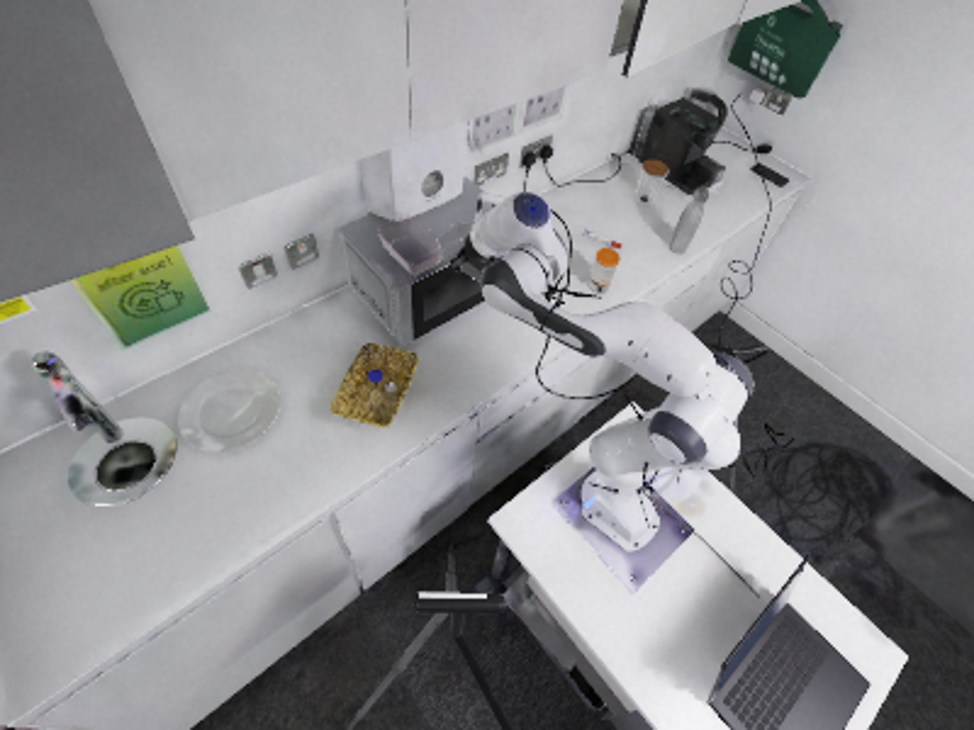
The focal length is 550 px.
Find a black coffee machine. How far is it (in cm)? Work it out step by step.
Position in the image: (680, 139)
Endpoints: (650, 125), (725, 168)
Apparent size = sqrt((725 - 650)^2 + (168 - 125)^2) = 86 px
True size ≈ 34.9 cm
Distance = focal length * true size / apparent size = 550 * 34.9 / 86 = 223.2 cm
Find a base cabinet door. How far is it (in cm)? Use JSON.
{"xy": [393, 500], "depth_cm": 150.3}
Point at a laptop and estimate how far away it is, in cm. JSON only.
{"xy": [799, 699], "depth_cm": 124.8}
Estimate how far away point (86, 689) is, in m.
1.062
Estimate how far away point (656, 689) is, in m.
1.251
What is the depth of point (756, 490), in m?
2.371
